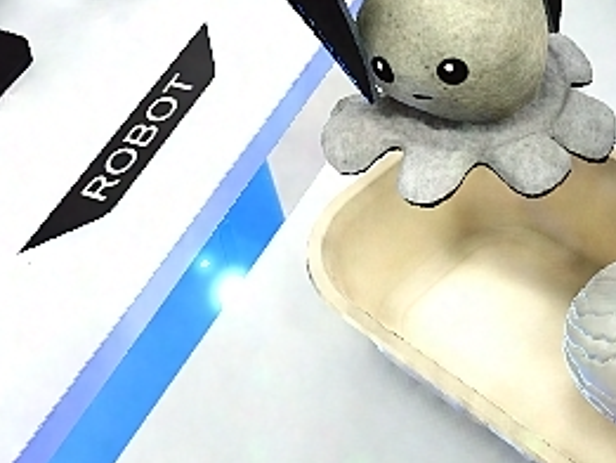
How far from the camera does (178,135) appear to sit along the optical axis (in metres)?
0.552

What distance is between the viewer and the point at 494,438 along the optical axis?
1.375 ft

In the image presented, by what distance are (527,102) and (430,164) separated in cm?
3.4

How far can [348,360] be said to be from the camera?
0.453 metres

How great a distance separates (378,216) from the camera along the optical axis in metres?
0.449

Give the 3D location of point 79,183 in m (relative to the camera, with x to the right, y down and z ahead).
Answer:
(-0.100, -0.021, 0.539)

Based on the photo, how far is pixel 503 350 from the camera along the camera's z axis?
1.437 ft

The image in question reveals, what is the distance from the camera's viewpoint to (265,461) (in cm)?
43.1

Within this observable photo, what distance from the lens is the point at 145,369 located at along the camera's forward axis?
804 mm

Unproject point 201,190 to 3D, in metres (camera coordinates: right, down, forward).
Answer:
(-0.046, -0.018, 0.529)

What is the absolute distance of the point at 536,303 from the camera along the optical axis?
449mm

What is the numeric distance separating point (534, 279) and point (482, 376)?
4.7 cm
